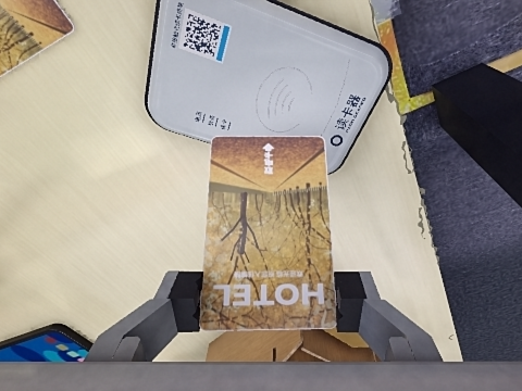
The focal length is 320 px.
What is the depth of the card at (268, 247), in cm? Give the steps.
Physical size ≈ 8.5 cm
Endpoints: (268, 136), (268, 329)
Apparent size = 329 − 136 = 193 px
Depth = focal length × physical size / apparent size = 320 × 8.5 / 193 = 14.1 cm
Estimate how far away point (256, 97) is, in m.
0.19
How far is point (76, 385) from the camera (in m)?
0.08
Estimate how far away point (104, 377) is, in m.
0.08
